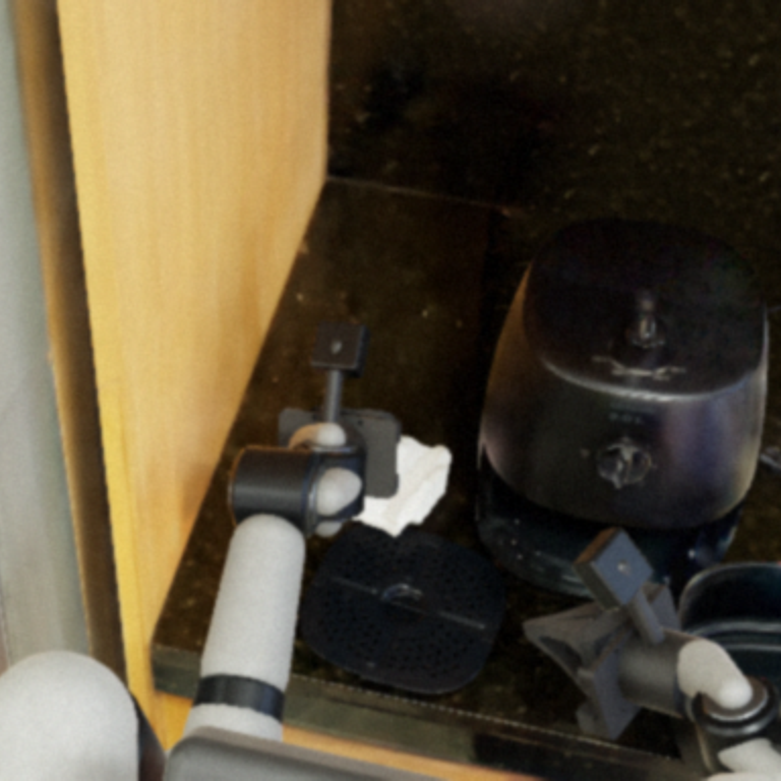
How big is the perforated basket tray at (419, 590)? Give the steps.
Real size ~ 16.1 cm
Edge pixels: (315, 573), (493, 644)
Size in pixels = sqrt((493 - 315)**2 + (644 - 573)**2) = 192 px
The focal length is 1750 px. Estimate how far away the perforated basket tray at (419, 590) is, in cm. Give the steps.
Depth = focal length * real size / size in pixels = 1750 * 16.1 / 192 = 146.7 cm
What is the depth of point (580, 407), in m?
1.304
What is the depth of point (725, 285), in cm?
135.8
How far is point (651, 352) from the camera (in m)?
1.307
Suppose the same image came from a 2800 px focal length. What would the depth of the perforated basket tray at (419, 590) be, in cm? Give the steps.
Depth = focal length * real size / size in pixels = 2800 * 16.1 / 192 = 234.8 cm
